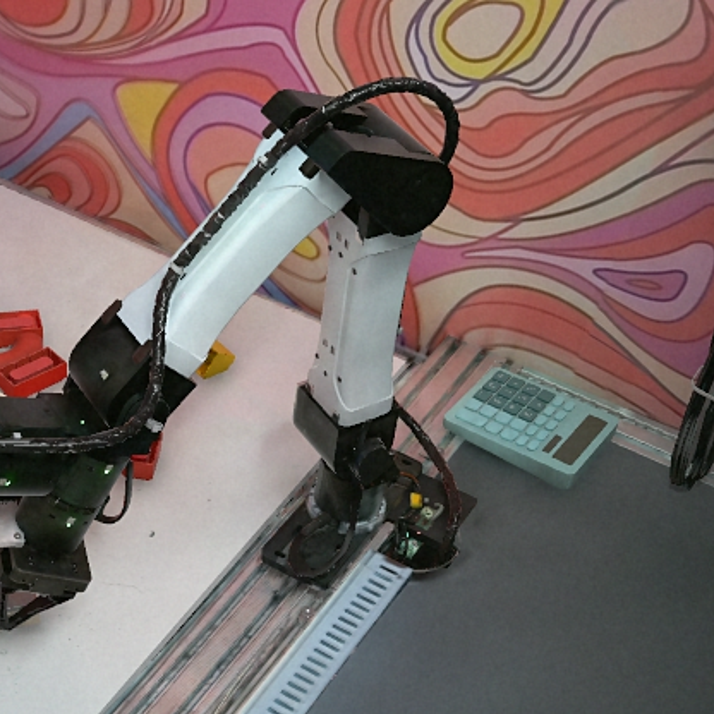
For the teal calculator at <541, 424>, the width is 0.15 m.
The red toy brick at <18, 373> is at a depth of 1.40 m.
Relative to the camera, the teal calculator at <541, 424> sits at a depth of 1.43 m.
